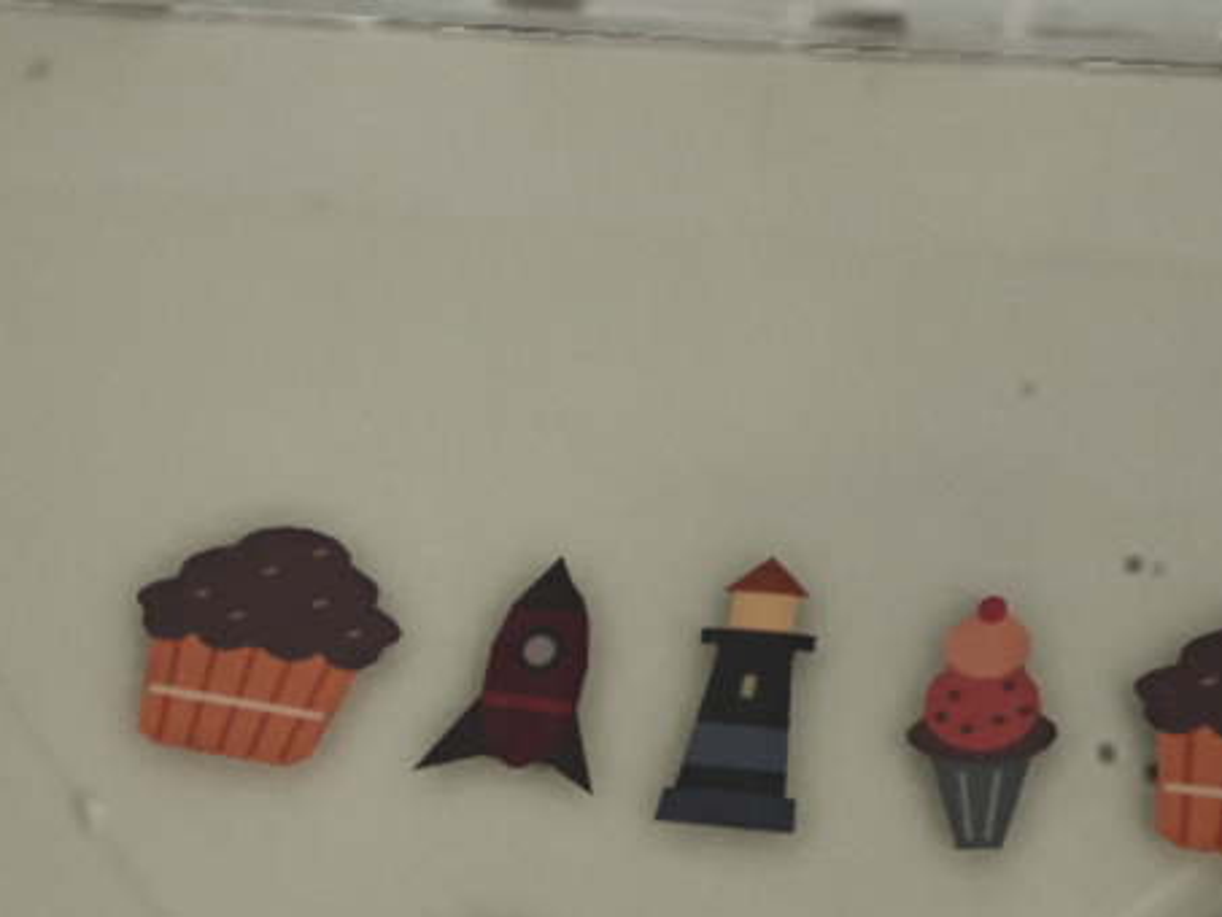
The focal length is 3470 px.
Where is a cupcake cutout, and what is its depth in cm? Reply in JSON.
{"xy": [289, 613], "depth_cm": 64.2}
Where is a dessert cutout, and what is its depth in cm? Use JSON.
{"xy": [969, 702], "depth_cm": 61.2}
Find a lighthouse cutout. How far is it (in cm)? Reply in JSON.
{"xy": [724, 737], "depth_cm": 61.7}
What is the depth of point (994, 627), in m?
0.62
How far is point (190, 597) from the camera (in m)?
0.65
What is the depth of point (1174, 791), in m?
0.60
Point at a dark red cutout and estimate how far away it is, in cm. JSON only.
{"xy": [527, 713], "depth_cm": 62.6}
